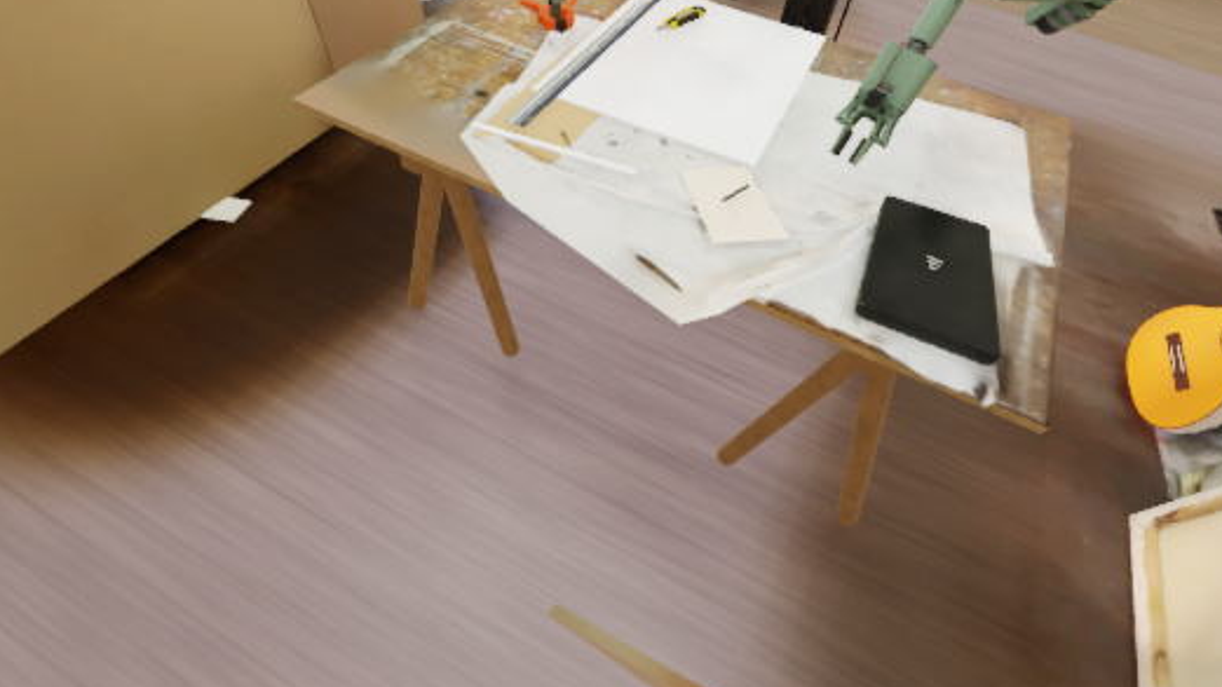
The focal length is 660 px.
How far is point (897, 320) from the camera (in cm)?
107.5
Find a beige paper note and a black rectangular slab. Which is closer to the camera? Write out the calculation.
Beige paper note: at (740, 219), depth ≈ 123.4 cm
Black rectangular slab: at (920, 296), depth ≈ 111.1 cm
Depths: 111.1 < 123.4
Closer to the camera: black rectangular slab
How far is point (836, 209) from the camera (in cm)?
129.3
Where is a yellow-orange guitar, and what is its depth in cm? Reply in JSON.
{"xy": [1185, 371], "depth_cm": 186.1}
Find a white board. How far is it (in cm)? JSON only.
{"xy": [737, 71], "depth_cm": 158.5}
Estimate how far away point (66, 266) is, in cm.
180.1
